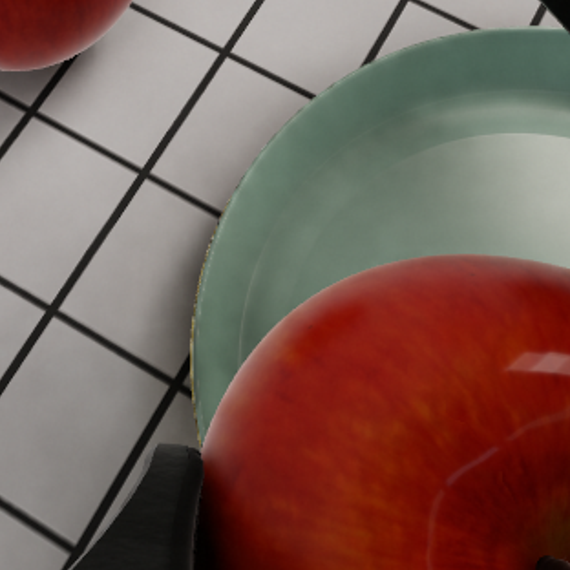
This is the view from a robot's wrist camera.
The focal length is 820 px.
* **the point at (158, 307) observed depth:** 22.4 cm.
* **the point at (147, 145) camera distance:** 23.7 cm.
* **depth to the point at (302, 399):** 10.0 cm.
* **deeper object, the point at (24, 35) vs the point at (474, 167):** The point at (474, 167).
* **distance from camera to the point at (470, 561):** 9.3 cm.
